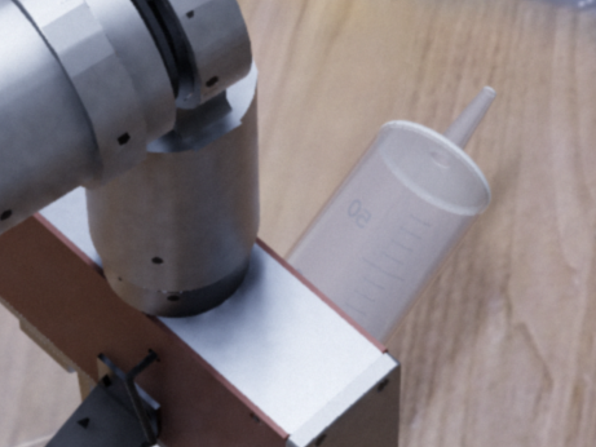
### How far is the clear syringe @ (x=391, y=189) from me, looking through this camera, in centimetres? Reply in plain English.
144 centimetres, roughly.

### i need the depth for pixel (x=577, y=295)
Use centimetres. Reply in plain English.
152 centimetres.

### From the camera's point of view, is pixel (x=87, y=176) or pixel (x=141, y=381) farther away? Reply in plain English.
Pixel (x=141, y=381).

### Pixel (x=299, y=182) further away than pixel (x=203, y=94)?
yes

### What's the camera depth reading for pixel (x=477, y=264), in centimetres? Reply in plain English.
It's 152 centimetres away.

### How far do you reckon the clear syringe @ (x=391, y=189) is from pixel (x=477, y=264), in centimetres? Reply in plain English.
Looks like 10 centimetres.

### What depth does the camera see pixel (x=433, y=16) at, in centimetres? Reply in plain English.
That's 156 centimetres.

